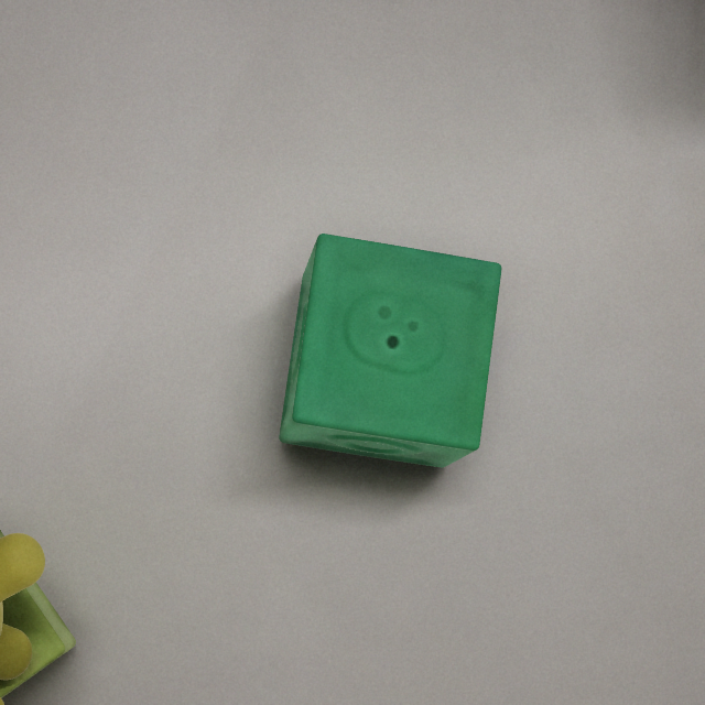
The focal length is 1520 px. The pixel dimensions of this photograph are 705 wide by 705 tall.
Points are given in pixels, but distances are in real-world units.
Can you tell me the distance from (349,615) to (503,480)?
0.065m

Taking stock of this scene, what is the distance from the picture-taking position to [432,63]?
50.1cm

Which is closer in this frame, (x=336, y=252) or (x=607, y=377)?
(x=336, y=252)

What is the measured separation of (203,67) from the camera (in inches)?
19.33

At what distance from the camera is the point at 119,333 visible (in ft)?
1.554

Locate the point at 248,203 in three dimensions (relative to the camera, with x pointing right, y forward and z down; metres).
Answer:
(-0.033, 0.485, -0.048)

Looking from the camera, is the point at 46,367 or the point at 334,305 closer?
the point at 334,305

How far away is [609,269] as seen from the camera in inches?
19.55

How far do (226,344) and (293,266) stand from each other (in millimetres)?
33

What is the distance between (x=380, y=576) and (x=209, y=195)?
132 millimetres

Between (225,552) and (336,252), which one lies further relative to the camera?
(225,552)

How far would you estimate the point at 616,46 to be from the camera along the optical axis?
51.0cm

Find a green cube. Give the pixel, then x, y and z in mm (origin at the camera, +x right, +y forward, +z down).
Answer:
(416, 334), at (18, 429, -5)

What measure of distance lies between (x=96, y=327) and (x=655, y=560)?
191 millimetres

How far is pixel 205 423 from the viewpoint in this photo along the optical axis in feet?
1.550

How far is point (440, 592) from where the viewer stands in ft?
1.551

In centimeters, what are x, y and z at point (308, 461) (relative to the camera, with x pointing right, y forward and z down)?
(-1.4, 47.4, 3.4)

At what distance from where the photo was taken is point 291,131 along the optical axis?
19.33 inches
